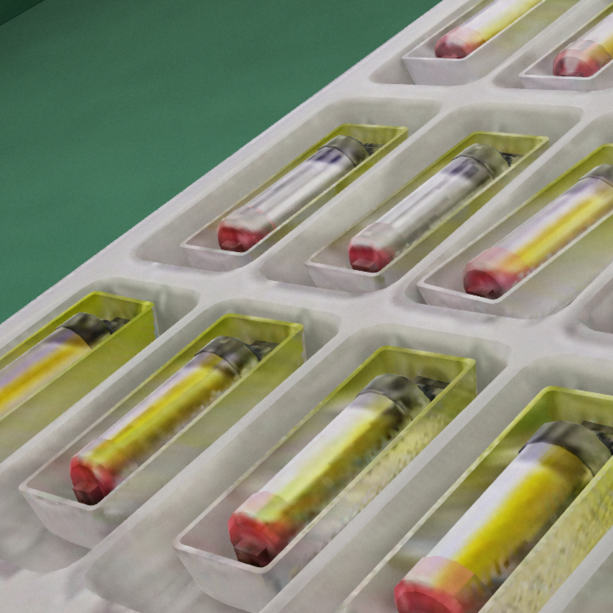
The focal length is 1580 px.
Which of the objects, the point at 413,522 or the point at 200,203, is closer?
the point at 413,522

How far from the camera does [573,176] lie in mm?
423

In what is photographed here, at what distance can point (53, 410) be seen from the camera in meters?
0.405

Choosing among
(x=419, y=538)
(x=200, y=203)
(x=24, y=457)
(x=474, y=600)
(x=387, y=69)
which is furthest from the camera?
(x=387, y=69)

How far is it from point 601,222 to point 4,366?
0.528ft

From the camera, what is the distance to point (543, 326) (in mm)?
356

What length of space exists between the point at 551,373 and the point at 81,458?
10.7 centimetres

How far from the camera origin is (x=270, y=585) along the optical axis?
310 millimetres

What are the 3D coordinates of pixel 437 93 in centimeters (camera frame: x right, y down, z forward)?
(4.1, -6.6, 49.3)

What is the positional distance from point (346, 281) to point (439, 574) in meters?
0.136

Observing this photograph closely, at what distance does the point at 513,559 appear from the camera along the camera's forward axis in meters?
0.294

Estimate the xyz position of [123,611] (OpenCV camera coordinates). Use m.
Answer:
(-0.036, 0.060, 0.308)

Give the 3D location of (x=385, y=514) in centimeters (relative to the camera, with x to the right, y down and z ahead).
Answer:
(1.6, 4.1, 31.3)

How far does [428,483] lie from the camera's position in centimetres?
32.1

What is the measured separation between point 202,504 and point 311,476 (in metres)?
0.030

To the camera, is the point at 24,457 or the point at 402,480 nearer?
the point at 402,480

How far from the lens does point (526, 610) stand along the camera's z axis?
29.1 centimetres

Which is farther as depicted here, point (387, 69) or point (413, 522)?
point (387, 69)

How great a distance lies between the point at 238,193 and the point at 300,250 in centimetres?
5.7

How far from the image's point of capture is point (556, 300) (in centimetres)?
38.8

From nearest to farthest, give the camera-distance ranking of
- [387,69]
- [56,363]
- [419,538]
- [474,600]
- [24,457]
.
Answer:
[474,600] < [419,538] < [24,457] < [56,363] < [387,69]

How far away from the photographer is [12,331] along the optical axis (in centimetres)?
43.3

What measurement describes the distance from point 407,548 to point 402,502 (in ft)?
0.047
